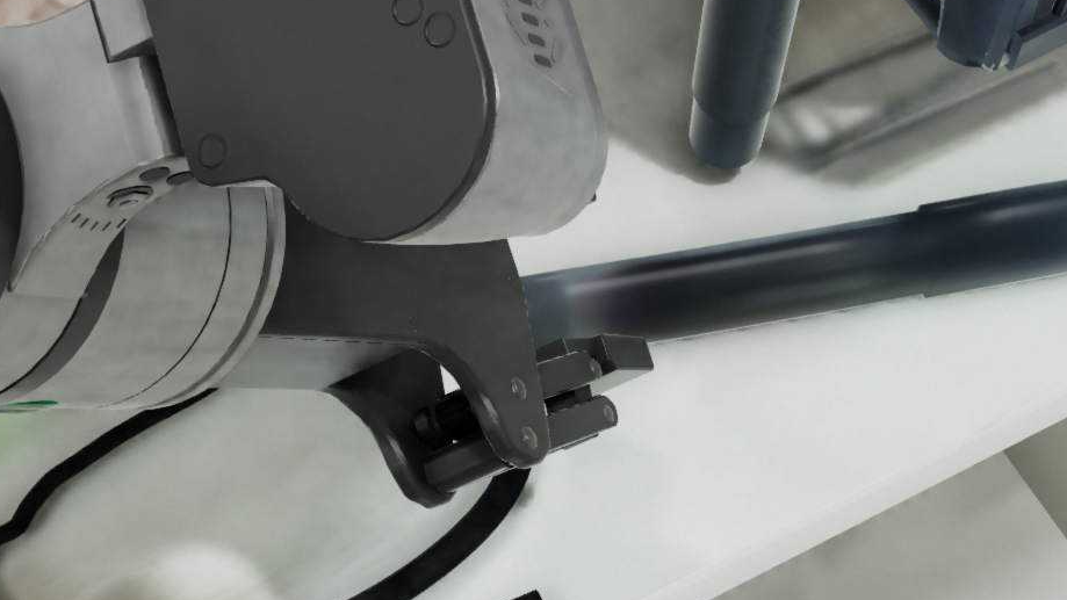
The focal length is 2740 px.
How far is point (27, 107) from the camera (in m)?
0.383
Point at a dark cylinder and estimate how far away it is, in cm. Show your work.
Position in the image: (947, 250)
Endpoints: (803, 230), (818, 314)
Apparent size = sqrt((818 - 803)^2 + (314 - 230)^2) = 85 px
Physical size: about 2.0 cm
Depth = focal length * physical size / apparent size = 2740 * 2.0 / 85 = 64.5 cm
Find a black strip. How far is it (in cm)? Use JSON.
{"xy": [484, 514], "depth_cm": 59.0}
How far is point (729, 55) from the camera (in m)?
0.603
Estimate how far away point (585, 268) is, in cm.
61.2
